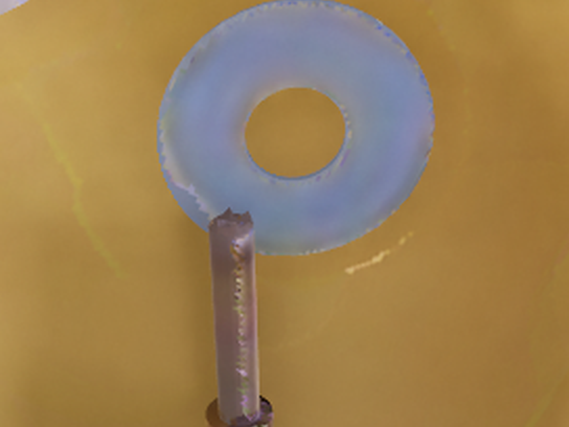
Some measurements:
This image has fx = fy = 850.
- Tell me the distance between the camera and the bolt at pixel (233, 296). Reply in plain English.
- The bolt at pixel (233, 296) sits about 105mm away.
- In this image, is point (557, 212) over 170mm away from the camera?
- No
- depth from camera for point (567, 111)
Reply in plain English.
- It's roughly 104mm from the lens.
